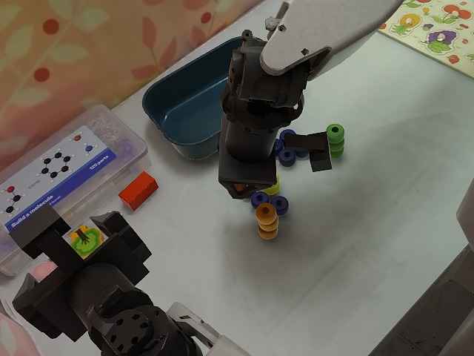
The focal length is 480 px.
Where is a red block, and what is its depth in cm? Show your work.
Location: (133, 199)
Edge pixels: (124, 204), (152, 177)
Size in pixels = √((152 − 124)² + (204 − 177)²) = 39 px
Physical size ≈ 6.0 cm
Distance = focal length × physical size / size in pixels = 480 × 6.0 / 39 = 73.8 cm
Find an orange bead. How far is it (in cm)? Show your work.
Location: (264, 212)
Edge pixels: (255, 213), (276, 213)
Size in pixels = 276 − 255 = 21 px
Physical size ≈ 2.8 cm
Distance = focal length × physical size / size in pixels = 480 × 2.8 / 21 = 64.0 cm
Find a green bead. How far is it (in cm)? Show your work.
Location: (335, 137)
Edge pixels: (335, 124), (335, 143)
Size in pixels = 143 − 124 = 19 px
Physical size ≈ 2.9 cm
Distance = focal length × physical size / size in pixels = 480 × 2.9 / 19 = 73.3 cm
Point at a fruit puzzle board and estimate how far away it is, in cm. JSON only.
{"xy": [456, 61], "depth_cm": 82.8}
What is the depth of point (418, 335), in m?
1.07
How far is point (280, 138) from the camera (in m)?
0.77
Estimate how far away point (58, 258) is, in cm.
43.5
